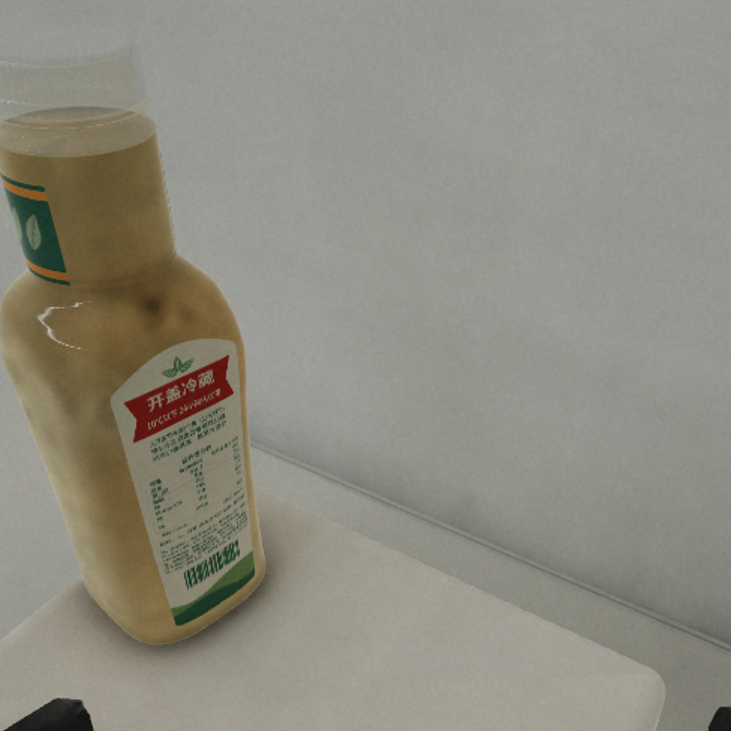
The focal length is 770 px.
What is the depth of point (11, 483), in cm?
56.0
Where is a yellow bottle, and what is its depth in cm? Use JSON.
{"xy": [143, 355], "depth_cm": 22.2}
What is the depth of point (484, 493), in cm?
51.4
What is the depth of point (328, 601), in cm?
31.6
